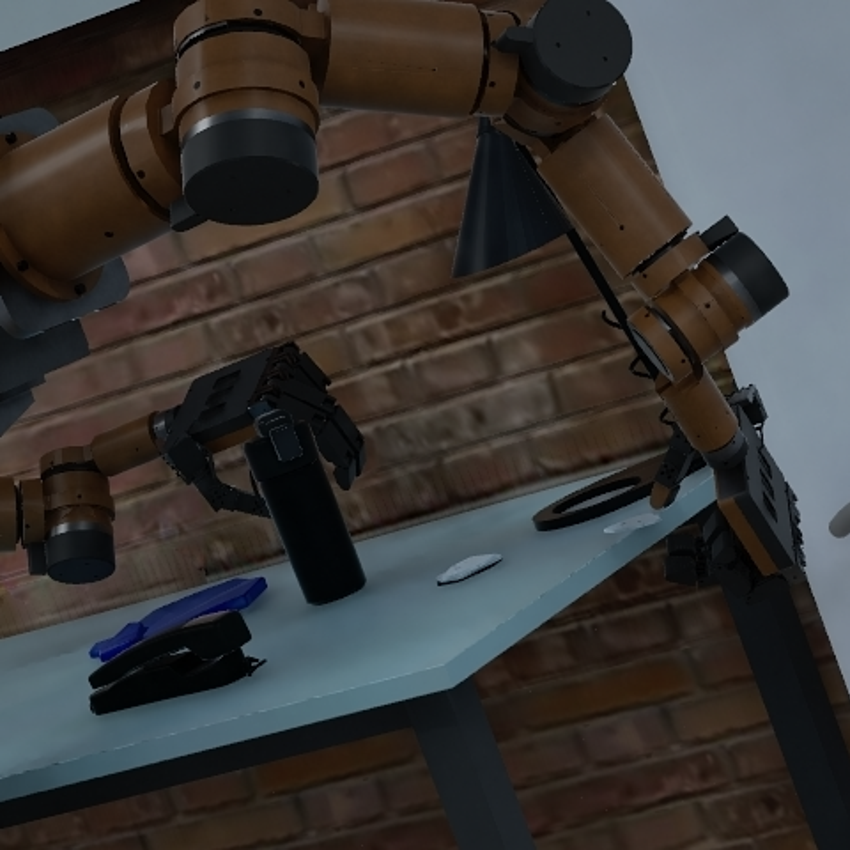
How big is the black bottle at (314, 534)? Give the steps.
True span ≈ 14.5 cm
Edge pixels: (290, 473), (340, 598)
Apparent span = sqrt((340 - 290)^2 + (598 - 473)^2) = 135 px
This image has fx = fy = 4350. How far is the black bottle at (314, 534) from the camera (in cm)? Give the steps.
Distance = focal length * true span / apparent span = 4350 * 14.5 / 135 = 467.2 cm
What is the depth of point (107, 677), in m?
4.402
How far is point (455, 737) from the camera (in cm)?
412.8
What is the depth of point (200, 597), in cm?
490.3
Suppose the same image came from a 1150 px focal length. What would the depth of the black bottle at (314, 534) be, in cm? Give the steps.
Distance = focal length * true span / apparent span = 1150 * 14.5 / 135 = 123.5 cm
